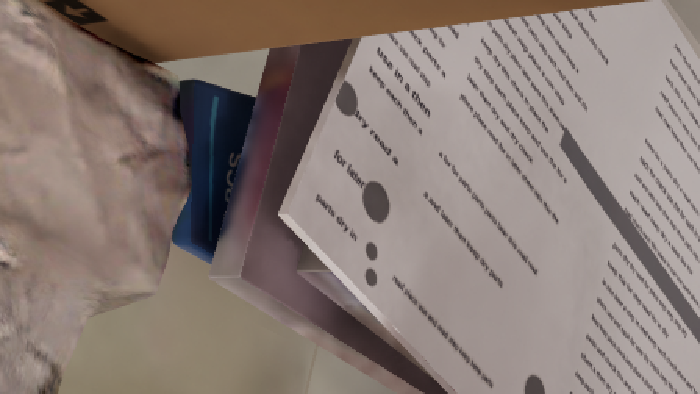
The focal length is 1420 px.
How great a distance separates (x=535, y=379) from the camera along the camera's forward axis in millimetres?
504

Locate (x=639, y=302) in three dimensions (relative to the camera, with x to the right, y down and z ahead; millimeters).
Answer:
(115, 42, 566)

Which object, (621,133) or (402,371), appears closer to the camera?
(402,371)

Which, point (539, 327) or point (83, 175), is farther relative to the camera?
point (539, 327)

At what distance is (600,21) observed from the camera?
0.551 meters

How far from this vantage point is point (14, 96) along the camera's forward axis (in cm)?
37.5

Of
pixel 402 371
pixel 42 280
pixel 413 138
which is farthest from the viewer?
pixel 402 371

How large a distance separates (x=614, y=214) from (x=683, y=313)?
0.069m

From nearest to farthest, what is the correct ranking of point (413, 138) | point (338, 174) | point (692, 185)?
point (338, 174)
point (413, 138)
point (692, 185)

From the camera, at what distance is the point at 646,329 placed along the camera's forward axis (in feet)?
1.868

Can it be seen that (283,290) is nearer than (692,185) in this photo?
Yes

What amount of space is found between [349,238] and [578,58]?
0.507 feet

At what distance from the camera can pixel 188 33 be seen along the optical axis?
401 mm

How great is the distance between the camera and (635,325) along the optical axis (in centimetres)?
56.3

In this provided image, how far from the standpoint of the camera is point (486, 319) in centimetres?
48.2

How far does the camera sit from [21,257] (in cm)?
38.0

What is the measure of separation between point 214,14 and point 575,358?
0.708ft

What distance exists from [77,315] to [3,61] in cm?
7.8

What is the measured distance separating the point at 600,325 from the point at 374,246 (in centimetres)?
14.1

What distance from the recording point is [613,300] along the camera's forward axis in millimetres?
550

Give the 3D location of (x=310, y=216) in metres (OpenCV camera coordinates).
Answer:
(-0.012, 0.006, 0.414)

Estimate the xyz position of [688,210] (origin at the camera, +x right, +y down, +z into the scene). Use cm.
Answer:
(14.3, 0.6, 60.3)

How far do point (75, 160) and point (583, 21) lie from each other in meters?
0.231
